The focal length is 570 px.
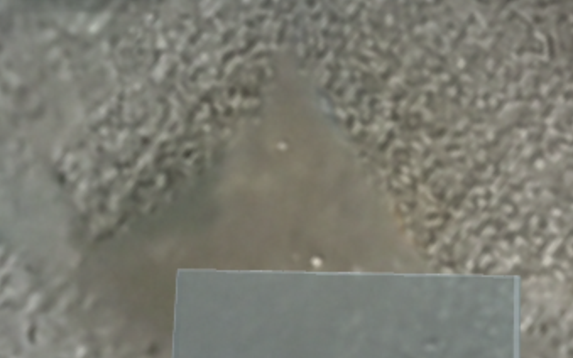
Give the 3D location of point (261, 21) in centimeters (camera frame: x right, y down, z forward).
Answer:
(-0.8, -5.2, 19.4)

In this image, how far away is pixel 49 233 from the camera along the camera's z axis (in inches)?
7.51

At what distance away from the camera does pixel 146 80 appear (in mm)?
195

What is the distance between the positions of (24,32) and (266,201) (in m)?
0.099

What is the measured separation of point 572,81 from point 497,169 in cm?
3.8

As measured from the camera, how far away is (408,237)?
0.582ft

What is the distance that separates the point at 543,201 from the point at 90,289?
148 millimetres

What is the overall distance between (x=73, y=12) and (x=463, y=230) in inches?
5.82

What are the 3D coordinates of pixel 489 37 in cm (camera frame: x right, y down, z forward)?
(6.7, -4.6, 18.5)

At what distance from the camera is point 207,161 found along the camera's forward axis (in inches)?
7.43

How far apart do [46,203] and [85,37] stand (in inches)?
2.22

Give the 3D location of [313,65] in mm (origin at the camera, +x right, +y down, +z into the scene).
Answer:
(9, -37, 190)

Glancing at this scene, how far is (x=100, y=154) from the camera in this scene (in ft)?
0.633

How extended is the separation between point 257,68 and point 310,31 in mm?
21

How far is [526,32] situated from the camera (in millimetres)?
184

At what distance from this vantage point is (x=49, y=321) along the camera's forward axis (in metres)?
0.186

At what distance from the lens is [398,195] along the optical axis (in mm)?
180

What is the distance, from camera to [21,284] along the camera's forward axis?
0.620ft
